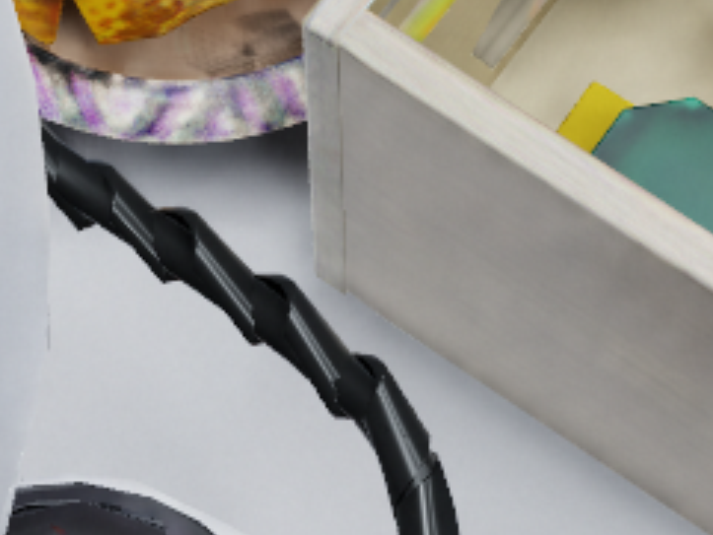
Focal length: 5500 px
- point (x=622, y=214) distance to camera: 108.6 cm
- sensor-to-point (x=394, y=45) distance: 110.0 cm
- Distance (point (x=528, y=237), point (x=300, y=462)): 11.7 cm
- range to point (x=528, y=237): 112.3 cm
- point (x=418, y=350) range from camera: 122.7 cm
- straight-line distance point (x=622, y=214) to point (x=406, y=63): 5.4 cm
